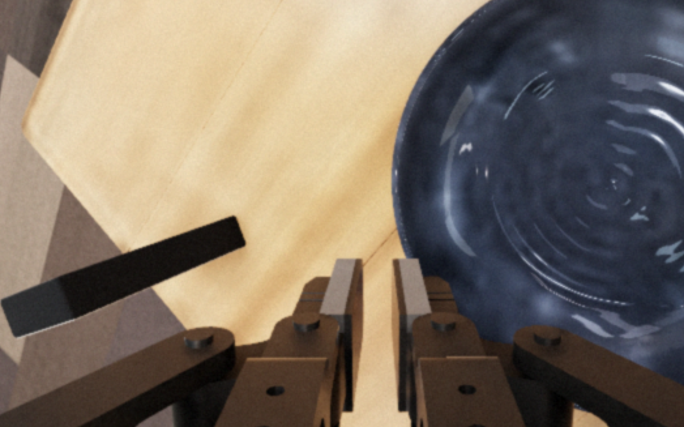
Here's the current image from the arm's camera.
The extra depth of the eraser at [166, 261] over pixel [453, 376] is 0.28 m.
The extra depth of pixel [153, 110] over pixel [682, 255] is 0.17 m.
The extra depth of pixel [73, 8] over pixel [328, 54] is 0.10 m.
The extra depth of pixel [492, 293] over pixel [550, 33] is 0.04 m.
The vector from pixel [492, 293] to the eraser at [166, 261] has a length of 0.19 m.
